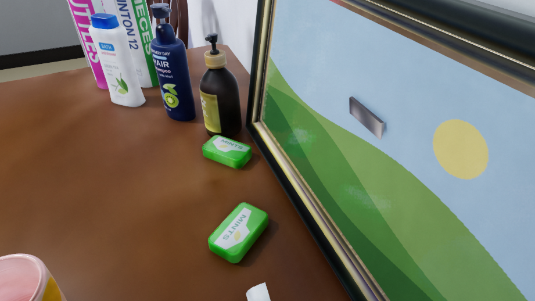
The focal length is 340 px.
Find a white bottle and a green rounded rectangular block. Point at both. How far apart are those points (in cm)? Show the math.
White bottle: at (114, 54), depth ≈ 72.2 cm
Green rounded rectangular block: at (246, 217), depth ≈ 49.9 cm
Gap in the image plane ≈ 41.1 cm
Depth gap = 72.2 - 49.9 = 22.3 cm
Distance = sqrt(gap in the image plane^2 + depth gap^2) = sqrt(41.1^2 + 22.3^2) = 46.8 cm
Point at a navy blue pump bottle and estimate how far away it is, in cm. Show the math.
Position in the image: (169, 67)
Edge pixels: (157, 3), (185, 121)
Size in the image = sqrt((185 - 157)^2 + (121 - 3)^2) = 121 px
True size ≈ 24.5 cm
Distance = focal length * true size / size in the image = 340 * 24.5 / 121 = 68.8 cm
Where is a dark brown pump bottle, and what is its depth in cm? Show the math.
Position in the image: (221, 118)
Edge pixels: (199, 87), (237, 83)
Size in the image = sqrt((237 - 199)^2 + (87 - 83)^2) = 38 px
True size ≈ 7.1 cm
Distance = focal length * true size / size in the image = 340 * 7.1 / 38 = 63.5 cm
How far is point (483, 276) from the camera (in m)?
0.267
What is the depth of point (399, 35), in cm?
32.1
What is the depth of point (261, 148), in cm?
63.7
